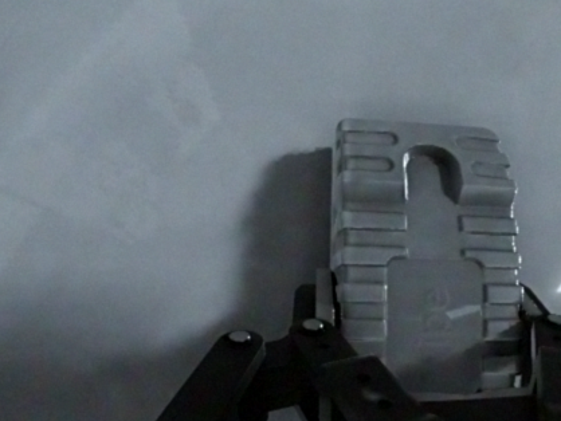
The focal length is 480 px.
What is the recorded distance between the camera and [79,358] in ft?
0.602

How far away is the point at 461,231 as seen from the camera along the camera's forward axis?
0.133 meters

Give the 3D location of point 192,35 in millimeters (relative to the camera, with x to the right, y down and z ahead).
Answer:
(-41, -80, 207)

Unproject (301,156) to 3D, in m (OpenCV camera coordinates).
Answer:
(0.008, -0.022, 0.192)

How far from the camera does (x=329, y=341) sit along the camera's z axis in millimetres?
114

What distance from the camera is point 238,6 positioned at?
209 mm

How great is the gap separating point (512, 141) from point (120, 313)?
0.179 metres

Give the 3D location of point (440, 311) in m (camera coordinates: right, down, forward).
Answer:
(0.045, 0.028, 0.127)

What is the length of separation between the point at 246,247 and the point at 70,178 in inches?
3.38

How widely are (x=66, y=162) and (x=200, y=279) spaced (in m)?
0.083

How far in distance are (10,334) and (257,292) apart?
0.116m

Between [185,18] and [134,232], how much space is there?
0.101 m

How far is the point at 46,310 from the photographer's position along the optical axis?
0.619 feet

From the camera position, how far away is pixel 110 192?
0.196 m

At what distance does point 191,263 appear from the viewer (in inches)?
7.38

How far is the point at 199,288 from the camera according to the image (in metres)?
0.185

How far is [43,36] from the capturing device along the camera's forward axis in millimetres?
215
